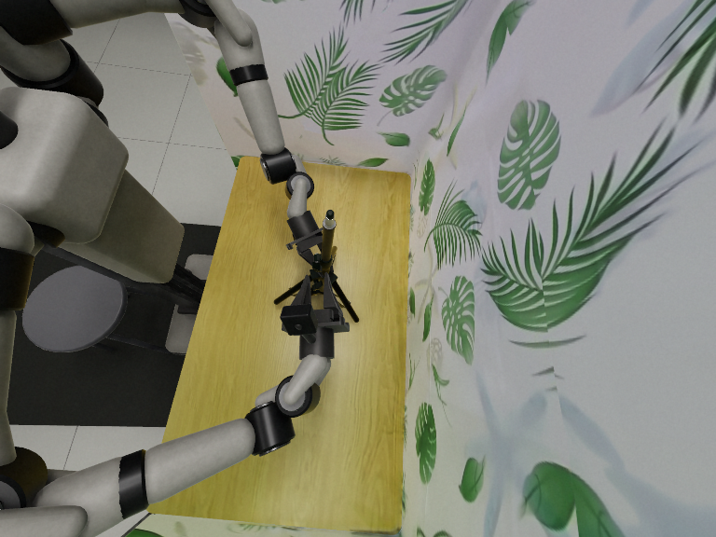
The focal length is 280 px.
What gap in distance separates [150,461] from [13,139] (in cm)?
43.9

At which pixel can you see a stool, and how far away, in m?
(79,296), 1.016 m

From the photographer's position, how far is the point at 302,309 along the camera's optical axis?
37.4cm

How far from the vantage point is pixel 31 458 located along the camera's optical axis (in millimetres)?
301

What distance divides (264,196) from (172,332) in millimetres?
808

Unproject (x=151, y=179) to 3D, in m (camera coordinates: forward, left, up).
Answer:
(1.693, 1.251, 0.539)

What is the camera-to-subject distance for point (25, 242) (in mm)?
298

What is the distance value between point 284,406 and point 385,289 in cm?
52.0

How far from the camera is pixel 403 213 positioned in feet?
3.165

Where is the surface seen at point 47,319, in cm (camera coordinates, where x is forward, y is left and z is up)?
(98.0, 109.1, -17.8)

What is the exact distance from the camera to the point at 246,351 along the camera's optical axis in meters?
0.764

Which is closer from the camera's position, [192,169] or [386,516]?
[386,516]

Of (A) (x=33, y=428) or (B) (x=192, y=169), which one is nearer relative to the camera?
(A) (x=33, y=428)

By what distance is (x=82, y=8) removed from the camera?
0.365 m

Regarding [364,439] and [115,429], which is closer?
[364,439]

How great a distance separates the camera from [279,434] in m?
0.396

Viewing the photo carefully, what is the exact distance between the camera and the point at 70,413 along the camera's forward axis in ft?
4.183

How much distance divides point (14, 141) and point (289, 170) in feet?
1.219

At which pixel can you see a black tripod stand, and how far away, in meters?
(325,261), 0.557 meters
